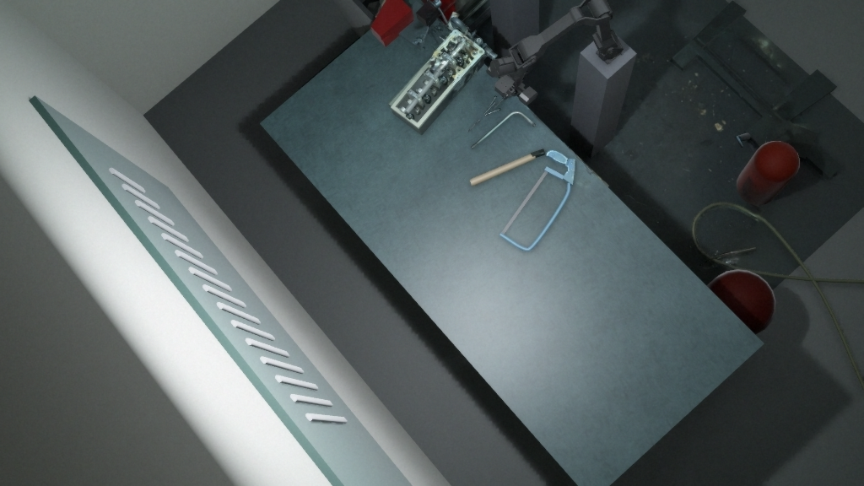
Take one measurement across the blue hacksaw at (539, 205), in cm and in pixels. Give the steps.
True size ≈ 35.5 cm
Edge pixels: (516, 246), (567, 157)
Apparent size = sqrt((567 - 516)^2 + (246 - 157)^2) = 103 px
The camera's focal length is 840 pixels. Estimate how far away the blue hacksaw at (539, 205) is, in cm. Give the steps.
Distance from the camera = focal length * true size / apparent size = 840 * 35.5 / 103 = 289.5 cm
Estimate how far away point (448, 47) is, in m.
2.960
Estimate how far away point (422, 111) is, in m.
2.916
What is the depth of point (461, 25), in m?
2.918
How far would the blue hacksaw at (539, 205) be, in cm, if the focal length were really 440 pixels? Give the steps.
Distance from the camera = focal length * true size / apparent size = 440 * 35.5 / 103 = 151.7 cm
